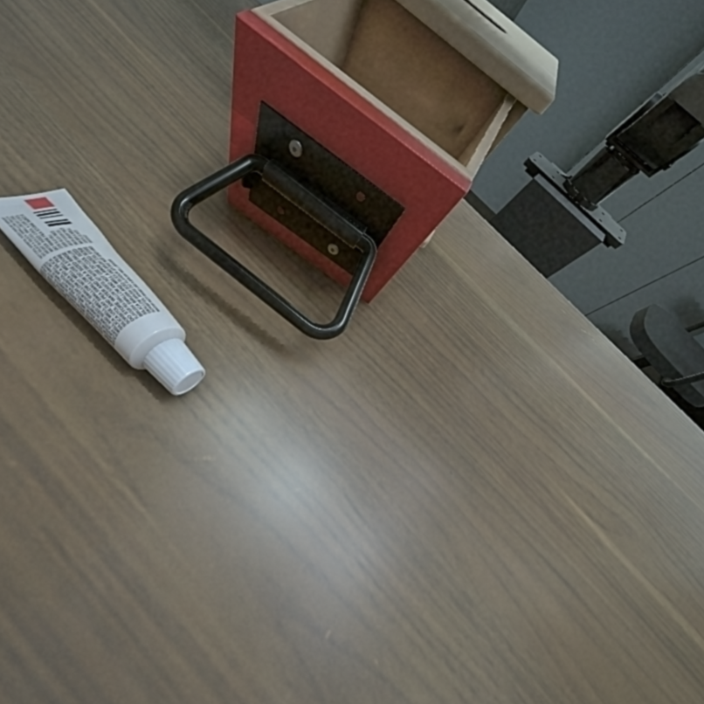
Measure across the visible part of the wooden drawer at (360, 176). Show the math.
Physical size ≈ 11.3 cm
Edges: (233, 73), (430, 233)
Size in the image = √((430 - 233)² + (233 - 73)²) = 254 px
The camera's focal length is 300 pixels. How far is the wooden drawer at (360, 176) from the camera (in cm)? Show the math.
Depth = focal length × physical size / size in the image = 300 × 11.3 / 254 = 13.3 cm
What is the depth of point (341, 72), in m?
0.123
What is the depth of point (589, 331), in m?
0.300
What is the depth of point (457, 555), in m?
0.147
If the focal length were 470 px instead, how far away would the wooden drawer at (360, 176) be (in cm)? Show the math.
Depth = focal length × physical size / size in the image = 470 × 11.3 / 254 = 20.9 cm
